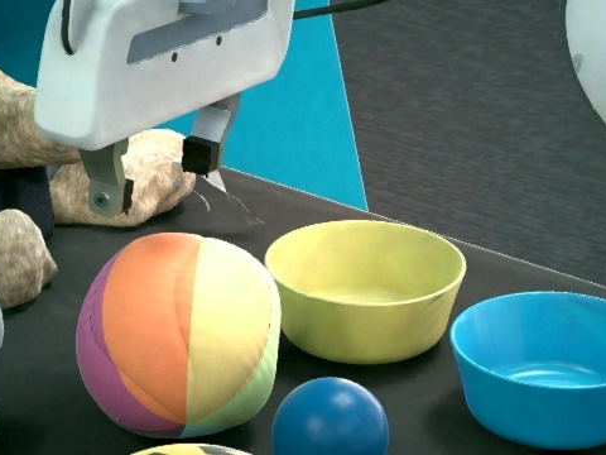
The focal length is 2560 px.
I'd like the distance from the camera to the blue bowl at (572, 388). In cm, please. Round it. Answer in JSON.
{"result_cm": 134}
Camera-to-yellow bowl at (390, 269) range in cm? Round it. Answer in JSON.
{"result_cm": 154}
Order pixel (22, 159) and the multicoloured ball at (150, 319) by distance to the camera: which is closest? Answer in JSON.
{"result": "multicoloured ball at (150, 319)"}
camera to pixel (302, 56) distance pls
In cm, please. Round it. Answer in JSON.
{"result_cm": 227}
what is distance between the yellow bowl at (390, 269) and pixel (355, 439)
In cm, please. Round it. Answer in JSON.
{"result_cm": 26}
Length of the straight line joining the blue bowl at (572, 388) and the multicoloured ball at (150, 319) in cm? Round it. Answer in JSON.
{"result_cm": 22}
